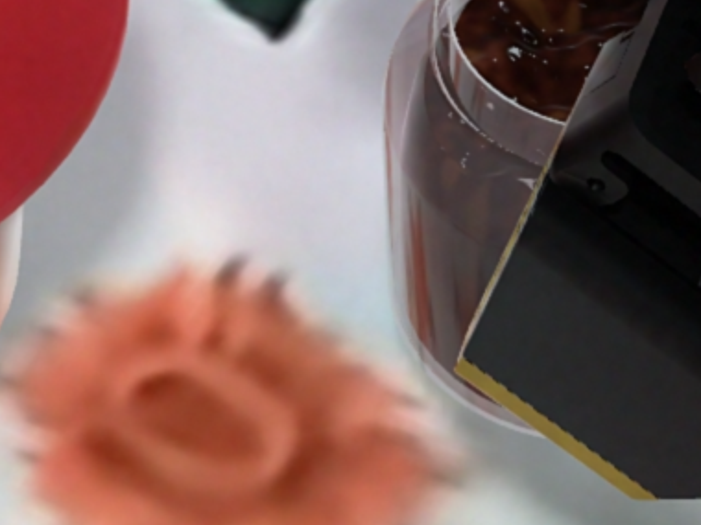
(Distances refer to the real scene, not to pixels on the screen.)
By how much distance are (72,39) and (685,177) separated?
12.6 cm

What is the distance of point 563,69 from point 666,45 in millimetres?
79

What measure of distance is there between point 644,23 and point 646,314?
3.7cm

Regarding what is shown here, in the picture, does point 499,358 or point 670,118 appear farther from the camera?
point 499,358

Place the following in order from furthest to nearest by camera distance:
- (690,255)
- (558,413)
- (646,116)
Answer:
1. (558,413)
2. (690,255)
3. (646,116)

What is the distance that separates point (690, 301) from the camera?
0.334 m

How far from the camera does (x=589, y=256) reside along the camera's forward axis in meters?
0.328

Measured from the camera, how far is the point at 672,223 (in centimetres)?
33.4

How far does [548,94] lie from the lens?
15.61 inches

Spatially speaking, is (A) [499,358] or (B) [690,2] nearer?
(B) [690,2]

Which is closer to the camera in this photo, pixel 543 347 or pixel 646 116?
pixel 646 116

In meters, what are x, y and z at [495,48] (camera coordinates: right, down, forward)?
(0.022, -0.032, 0.398)

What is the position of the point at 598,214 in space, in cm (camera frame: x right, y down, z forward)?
(3.1, -0.6, 32.9)

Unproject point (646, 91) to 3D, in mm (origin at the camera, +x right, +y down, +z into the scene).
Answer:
(35, -21, 314)

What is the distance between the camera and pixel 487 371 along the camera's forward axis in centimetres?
35.5

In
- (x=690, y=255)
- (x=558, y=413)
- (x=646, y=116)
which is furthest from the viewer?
(x=558, y=413)

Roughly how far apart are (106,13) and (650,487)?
115mm

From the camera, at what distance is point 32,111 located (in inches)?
15.57

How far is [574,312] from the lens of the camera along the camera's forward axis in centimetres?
33.5

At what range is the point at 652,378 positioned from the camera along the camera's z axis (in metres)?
0.340

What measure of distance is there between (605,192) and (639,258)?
14mm

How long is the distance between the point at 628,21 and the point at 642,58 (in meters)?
0.089

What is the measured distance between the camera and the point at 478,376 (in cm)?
35.7
